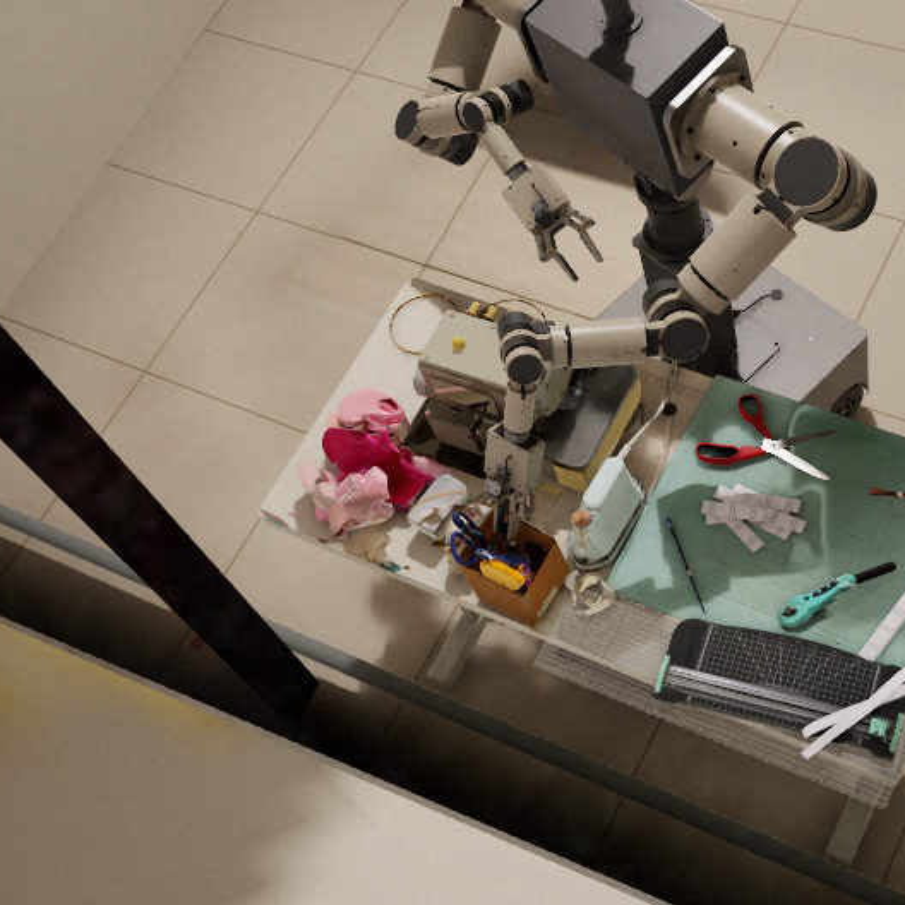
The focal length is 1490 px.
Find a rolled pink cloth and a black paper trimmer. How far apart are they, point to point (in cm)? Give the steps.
Rolled pink cloth: at (376, 407), depth ≈ 260.3 cm
Black paper trimmer: at (734, 686), depth ≈ 230.7 cm
Gap in the image plane ≈ 75.0 cm
Depth gap = 260.3 − 230.7 = 29.6 cm
Total distance = √(gap in the image plane² + depth gap²) = √(75.0² + 29.6²) = 80.6 cm
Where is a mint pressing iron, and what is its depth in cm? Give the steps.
Position in the image: (595, 521)
Edge pixels: (578, 558), (627, 470)
Size in pixels = √((627 − 578)² + (558 − 470)²) = 101 px
Actual size ≈ 16.5 cm
Depth = focal length × actual size ÷ size in pixels = 1490 × 16.5 ÷ 101 = 243.4 cm
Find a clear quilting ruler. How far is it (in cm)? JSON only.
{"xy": [617, 650], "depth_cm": 239.0}
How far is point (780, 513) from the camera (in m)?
2.45
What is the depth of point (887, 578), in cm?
237.1
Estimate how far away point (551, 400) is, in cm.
242.9
